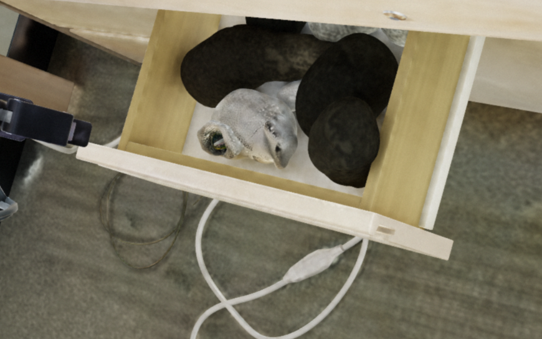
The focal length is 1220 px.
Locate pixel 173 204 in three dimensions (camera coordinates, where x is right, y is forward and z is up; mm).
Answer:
(-167, 2084, -60)

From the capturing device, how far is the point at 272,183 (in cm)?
115.0

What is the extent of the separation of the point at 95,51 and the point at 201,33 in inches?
39.01

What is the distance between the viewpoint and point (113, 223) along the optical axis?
85.09 inches

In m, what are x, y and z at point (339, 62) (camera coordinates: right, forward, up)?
(0.065, 1.155, 0.102)

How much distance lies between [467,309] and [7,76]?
3.135 feet

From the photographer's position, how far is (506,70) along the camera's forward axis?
4.597ft

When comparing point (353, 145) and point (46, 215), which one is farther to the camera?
point (46, 215)

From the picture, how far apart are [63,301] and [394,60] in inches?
46.73

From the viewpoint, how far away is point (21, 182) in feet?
7.658

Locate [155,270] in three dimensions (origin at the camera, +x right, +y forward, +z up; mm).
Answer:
(-197, 2075, -172)

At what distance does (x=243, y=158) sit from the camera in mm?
1289

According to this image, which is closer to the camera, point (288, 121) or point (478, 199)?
point (288, 121)

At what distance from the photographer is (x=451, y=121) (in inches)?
44.96

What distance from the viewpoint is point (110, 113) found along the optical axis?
222.9cm

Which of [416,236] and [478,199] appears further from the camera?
[478,199]

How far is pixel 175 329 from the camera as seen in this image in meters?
2.019

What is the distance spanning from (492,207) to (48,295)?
892 millimetres

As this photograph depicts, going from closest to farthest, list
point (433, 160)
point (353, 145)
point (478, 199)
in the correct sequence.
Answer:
point (353, 145), point (433, 160), point (478, 199)

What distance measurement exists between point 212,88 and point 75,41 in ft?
3.642

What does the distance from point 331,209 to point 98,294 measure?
1.151 m

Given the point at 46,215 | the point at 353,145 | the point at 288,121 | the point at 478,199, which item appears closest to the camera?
the point at 353,145

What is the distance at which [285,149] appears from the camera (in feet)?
3.897
